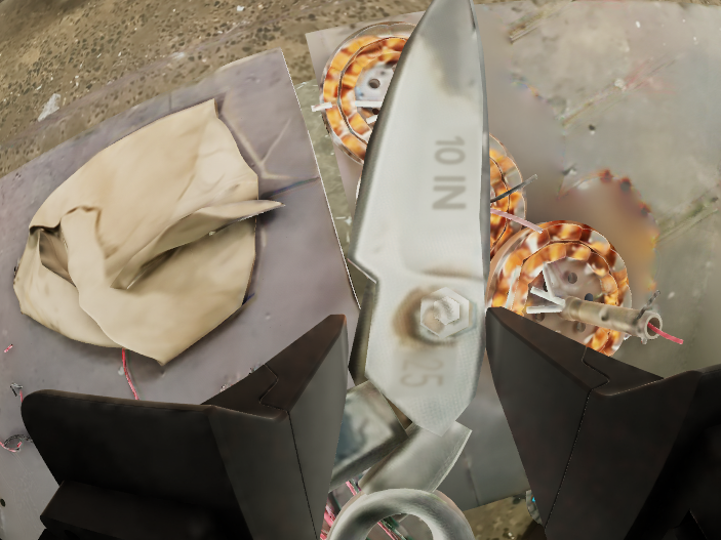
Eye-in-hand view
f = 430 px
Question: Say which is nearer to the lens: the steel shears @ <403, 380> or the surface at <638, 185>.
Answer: The steel shears @ <403, 380>

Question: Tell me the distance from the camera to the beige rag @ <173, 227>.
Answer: 0.28 m

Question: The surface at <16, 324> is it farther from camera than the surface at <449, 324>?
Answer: Yes

